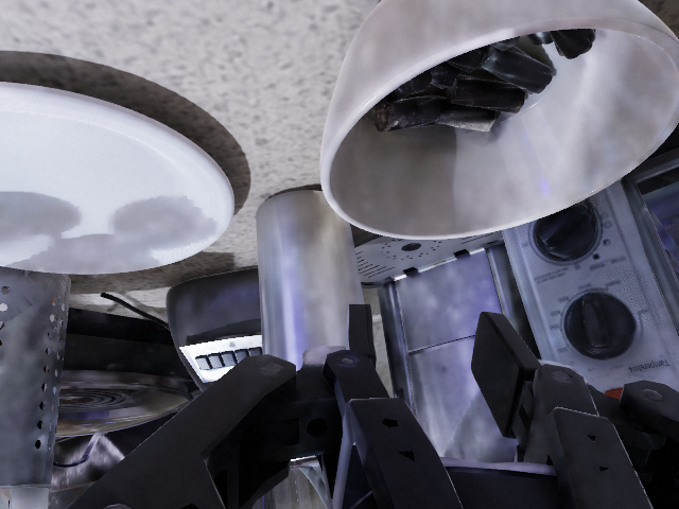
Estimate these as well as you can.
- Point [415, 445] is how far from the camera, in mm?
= 88
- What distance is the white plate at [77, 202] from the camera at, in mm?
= 363
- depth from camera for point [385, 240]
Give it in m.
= 0.440
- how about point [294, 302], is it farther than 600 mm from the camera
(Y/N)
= N.
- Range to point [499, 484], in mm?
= 92
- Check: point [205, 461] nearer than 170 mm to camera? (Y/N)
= Y.
